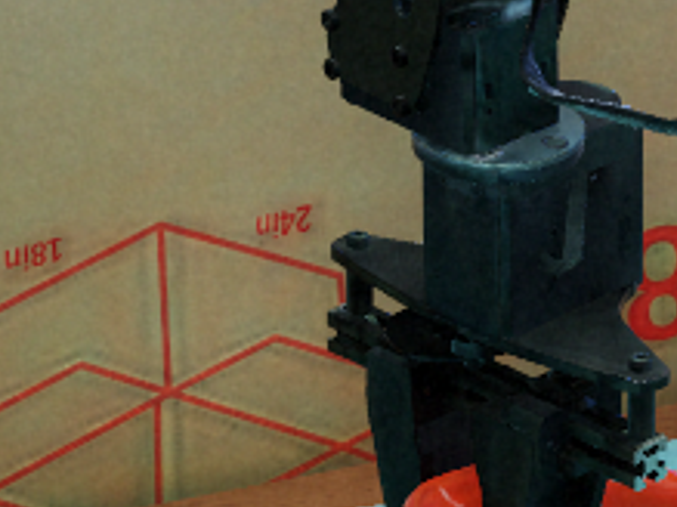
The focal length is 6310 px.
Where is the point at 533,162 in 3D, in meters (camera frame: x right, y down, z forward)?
(0.043, -0.020, 1.390)

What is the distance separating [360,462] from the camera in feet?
5.069

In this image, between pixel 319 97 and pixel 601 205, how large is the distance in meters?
0.116

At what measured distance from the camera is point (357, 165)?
1520 mm

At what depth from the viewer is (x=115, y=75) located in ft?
4.897

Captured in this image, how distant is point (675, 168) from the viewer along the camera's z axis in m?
1.549

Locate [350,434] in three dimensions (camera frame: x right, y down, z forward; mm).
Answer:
(3, 44, 1542)

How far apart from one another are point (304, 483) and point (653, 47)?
136 millimetres

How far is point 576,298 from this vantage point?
4.666ft

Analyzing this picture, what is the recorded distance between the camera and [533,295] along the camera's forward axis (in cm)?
141.1

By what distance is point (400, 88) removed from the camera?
139.3 centimetres

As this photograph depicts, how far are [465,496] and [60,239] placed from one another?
131mm

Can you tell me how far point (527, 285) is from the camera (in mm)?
1408

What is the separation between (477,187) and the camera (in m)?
1.399

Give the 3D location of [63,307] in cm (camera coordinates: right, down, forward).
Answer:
(-6.6, 1.3, 150.6)
